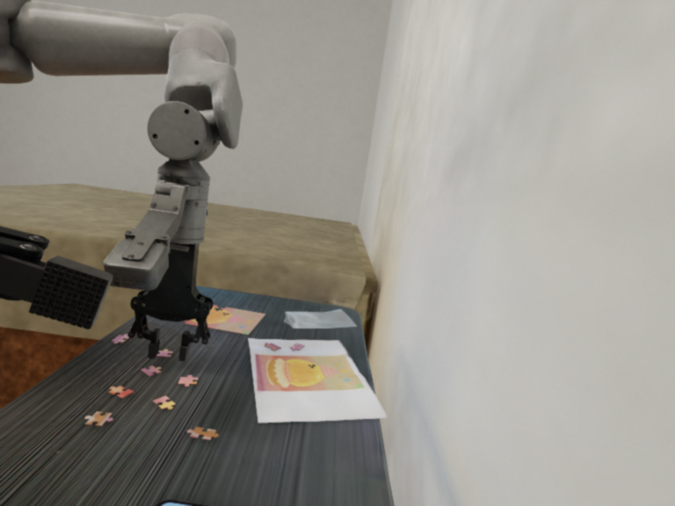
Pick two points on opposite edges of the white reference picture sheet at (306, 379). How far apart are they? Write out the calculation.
Real span ≈ 15.0 cm
Edges: (253, 380), (364, 378)
Apparent span = √((364 − 253)² + (380 − 378)²) = 111 px
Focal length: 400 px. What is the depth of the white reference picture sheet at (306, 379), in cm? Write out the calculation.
Depth = focal length × real span / apparent span = 400 × 15.0 / 111 = 54.1 cm
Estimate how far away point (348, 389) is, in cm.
52.0
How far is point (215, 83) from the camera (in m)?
0.455
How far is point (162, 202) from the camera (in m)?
0.407
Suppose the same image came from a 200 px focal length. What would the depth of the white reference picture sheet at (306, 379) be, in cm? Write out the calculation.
Depth = focal length × real span / apparent span = 200 × 15.0 / 111 = 27.0 cm
